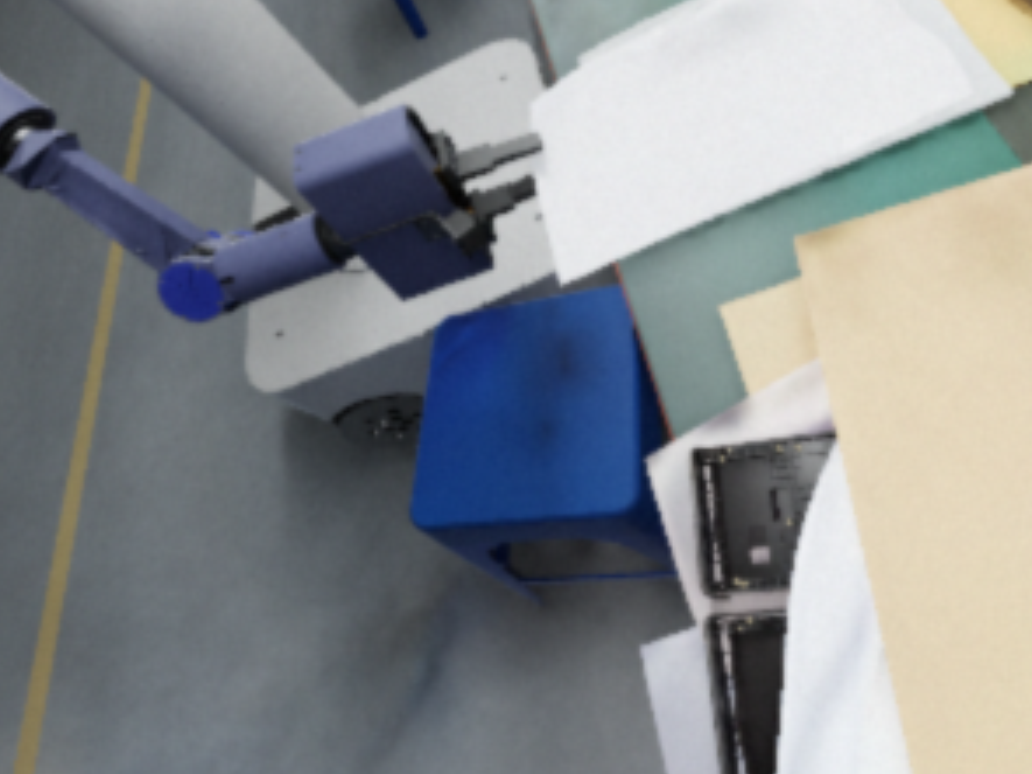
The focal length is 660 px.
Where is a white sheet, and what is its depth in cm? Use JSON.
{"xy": [655, 106], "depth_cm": 47.3}
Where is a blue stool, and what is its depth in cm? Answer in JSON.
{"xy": [491, 460], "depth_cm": 72.0}
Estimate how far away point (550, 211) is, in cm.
46.3
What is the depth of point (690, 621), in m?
0.957
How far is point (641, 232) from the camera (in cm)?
42.4
